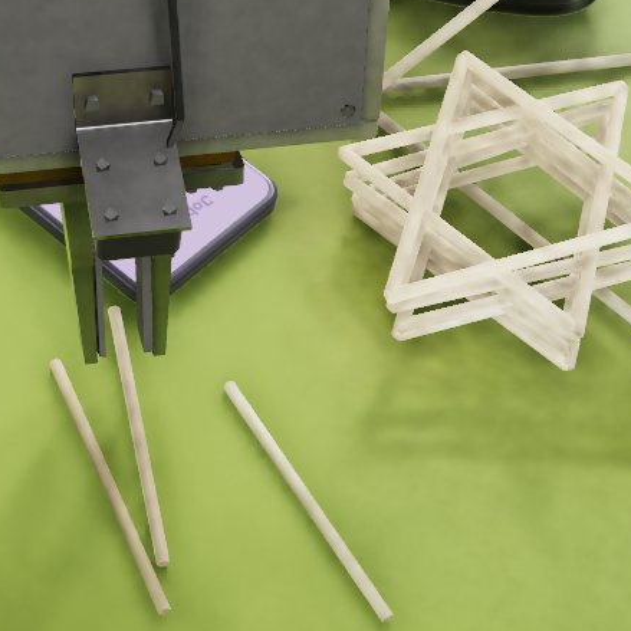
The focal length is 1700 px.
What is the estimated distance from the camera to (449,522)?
55.7 centimetres

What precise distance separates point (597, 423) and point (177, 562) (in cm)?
15.4

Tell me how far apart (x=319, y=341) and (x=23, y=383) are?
10.3cm

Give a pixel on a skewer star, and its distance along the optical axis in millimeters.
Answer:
(449,255), 591 millimeters

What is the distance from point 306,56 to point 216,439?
0.476 ft

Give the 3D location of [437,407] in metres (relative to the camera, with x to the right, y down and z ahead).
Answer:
(0.042, 0.032, 0.583)

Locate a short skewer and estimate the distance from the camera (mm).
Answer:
[117,318], 584 mm

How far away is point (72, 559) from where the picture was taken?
53.4cm

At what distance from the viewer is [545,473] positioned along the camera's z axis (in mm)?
572

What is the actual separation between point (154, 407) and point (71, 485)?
0.040 meters

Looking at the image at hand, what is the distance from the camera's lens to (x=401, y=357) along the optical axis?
0.593 metres

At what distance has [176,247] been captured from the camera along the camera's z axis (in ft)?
1.573

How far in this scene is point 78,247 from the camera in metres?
0.516

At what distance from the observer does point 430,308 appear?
0.607 m

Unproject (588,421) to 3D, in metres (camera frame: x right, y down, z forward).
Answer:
(0.094, 0.037, 0.586)

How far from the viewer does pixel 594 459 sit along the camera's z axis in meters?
0.577
